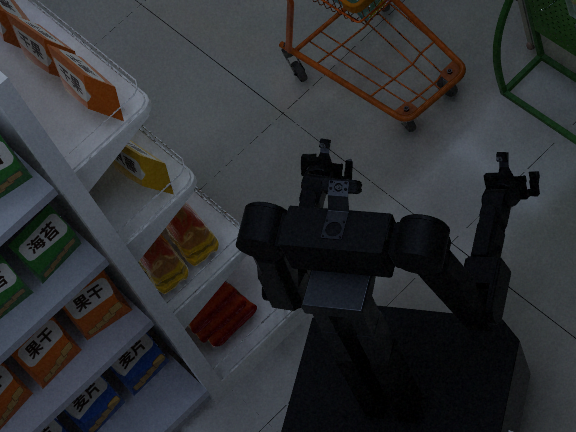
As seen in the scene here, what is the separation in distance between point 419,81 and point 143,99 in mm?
1541

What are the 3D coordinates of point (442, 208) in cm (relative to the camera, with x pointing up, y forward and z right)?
(2.3, 489.5, 48.0)

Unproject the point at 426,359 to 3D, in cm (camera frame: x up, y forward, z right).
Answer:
(-39.6, 435.4, 38.2)

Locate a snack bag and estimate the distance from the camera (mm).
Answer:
[196, 247], 4391 mm

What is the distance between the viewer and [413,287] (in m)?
4.775

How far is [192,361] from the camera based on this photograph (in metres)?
4.530

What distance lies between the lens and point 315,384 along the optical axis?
440.7 cm

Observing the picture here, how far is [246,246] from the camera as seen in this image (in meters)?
3.832

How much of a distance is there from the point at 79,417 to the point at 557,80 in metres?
1.843

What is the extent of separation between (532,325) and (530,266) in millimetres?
198

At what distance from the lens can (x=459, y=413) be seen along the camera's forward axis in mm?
4241

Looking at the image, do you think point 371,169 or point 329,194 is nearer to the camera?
point 329,194

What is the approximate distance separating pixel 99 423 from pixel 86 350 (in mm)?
320

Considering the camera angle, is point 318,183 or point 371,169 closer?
point 318,183

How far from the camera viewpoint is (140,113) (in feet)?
12.612

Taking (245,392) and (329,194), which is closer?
(329,194)

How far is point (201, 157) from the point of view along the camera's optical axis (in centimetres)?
526.1

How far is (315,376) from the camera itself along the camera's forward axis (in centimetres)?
442.1
